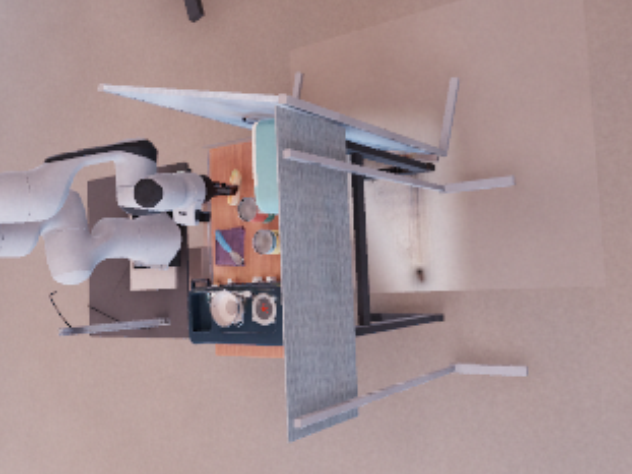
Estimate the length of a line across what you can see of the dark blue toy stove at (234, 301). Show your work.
Real size ≈ 17.9 cm
Opposite edges: (234, 278), (236, 345)
Size in the image = √((236 − 234)² + (345 − 278)²) = 67 px
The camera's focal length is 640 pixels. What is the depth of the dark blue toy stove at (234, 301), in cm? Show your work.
Distance from the camera = focal length × real size ÷ size in the image = 640 × 17.9 ÷ 67 = 171.0 cm
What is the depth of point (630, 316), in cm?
187.0
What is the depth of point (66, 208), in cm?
162.2
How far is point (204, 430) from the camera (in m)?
2.806
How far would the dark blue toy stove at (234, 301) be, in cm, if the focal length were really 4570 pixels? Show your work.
Distance from the camera = focal length × real size ÷ size in the image = 4570 × 17.9 ÷ 67 = 1220.9 cm
